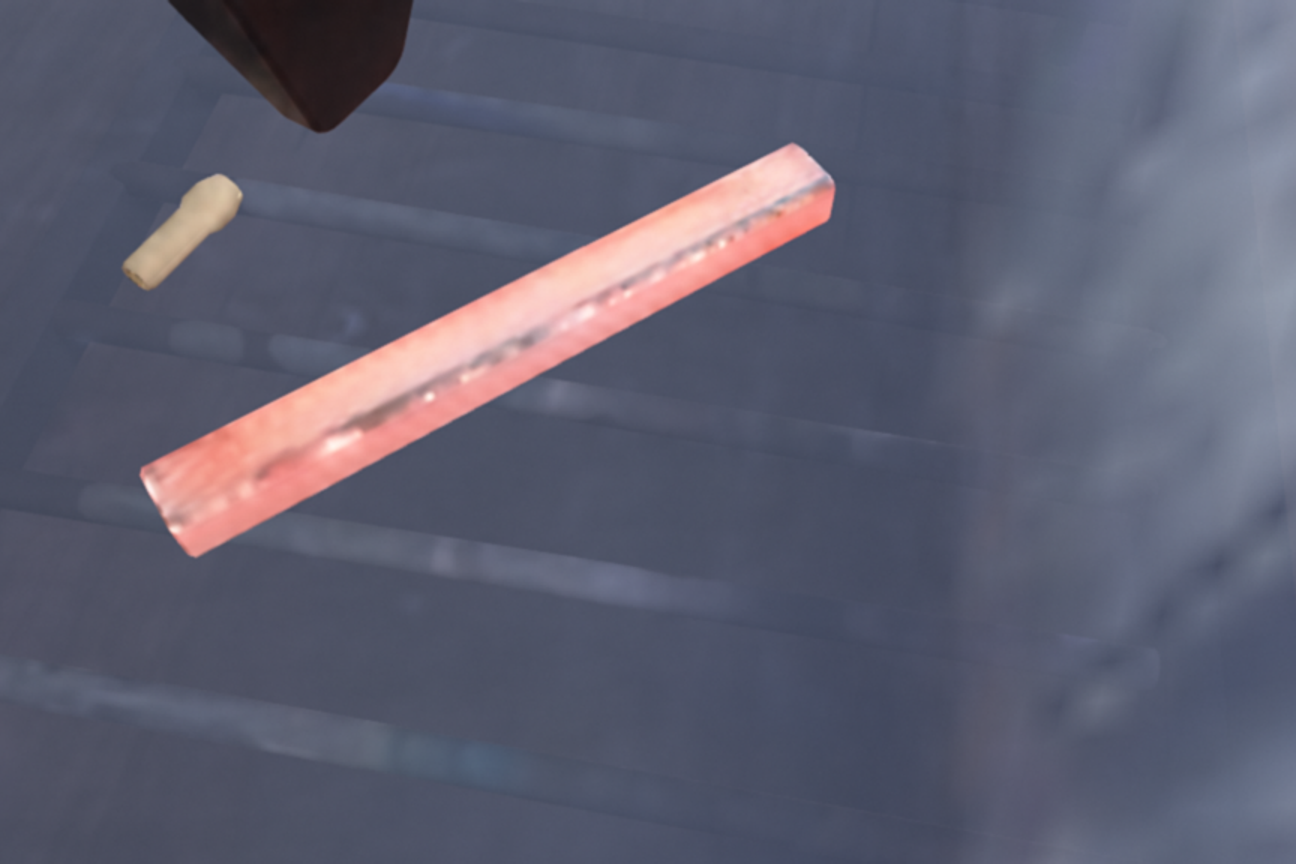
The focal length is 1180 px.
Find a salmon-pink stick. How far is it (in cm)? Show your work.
Position in the image: (464, 371)
Edge pixels: (162, 515), (832, 180)
Span in pixels = sqrt((832 - 162)**2 + (515 - 180)**2) = 749 px
Actual span ~ 8.0 cm
Depth = focal length * actual span / span in pixels = 1180 * 8.0 / 749 = 12.6 cm
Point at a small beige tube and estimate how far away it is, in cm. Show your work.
Position in the image: (197, 219)
Edge pixels: (133, 282), (232, 183)
Span in pixels = sqrt((232 - 133)**2 + (282 - 183)**2) = 140 px
Actual span ~ 1.6 cm
Depth = focal length * actual span / span in pixels = 1180 * 1.6 / 140 = 13.5 cm
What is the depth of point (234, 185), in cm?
13.7
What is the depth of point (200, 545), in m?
0.115
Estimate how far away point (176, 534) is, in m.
0.112
